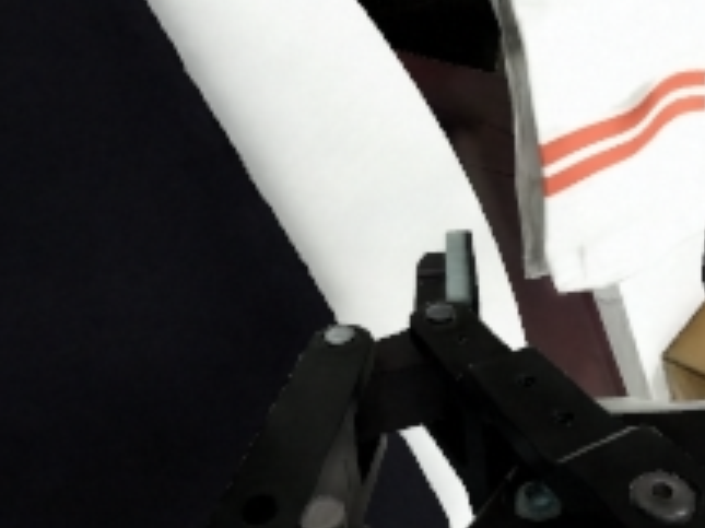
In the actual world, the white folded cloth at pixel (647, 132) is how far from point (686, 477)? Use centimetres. Around 25.6 centimetres
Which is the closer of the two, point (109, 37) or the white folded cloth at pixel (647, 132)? Point (109, 37)
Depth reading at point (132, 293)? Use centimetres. Around 20.5 centimetres
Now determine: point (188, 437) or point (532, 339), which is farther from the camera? Point (532, 339)
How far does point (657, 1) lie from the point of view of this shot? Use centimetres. Around 27.5 centimetres
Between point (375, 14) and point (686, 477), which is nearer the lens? Point (686, 477)
